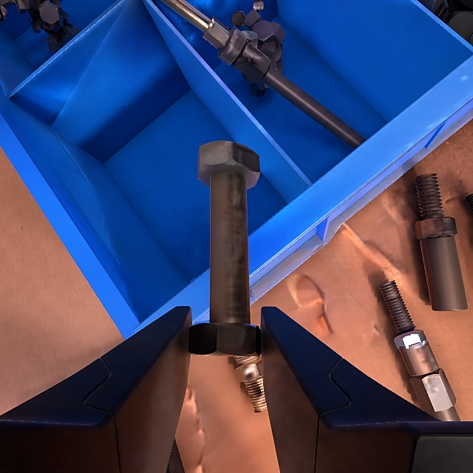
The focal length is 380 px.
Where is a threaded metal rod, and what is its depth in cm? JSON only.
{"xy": [421, 357], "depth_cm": 25.7}
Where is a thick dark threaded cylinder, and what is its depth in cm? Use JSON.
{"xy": [446, 293], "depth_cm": 25.8}
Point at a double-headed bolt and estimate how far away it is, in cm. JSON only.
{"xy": [233, 337], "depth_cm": 9.3}
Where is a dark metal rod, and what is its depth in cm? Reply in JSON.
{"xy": [268, 75], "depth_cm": 25.4}
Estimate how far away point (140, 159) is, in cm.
33.7
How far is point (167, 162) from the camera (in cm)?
33.2
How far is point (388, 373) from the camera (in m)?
0.28
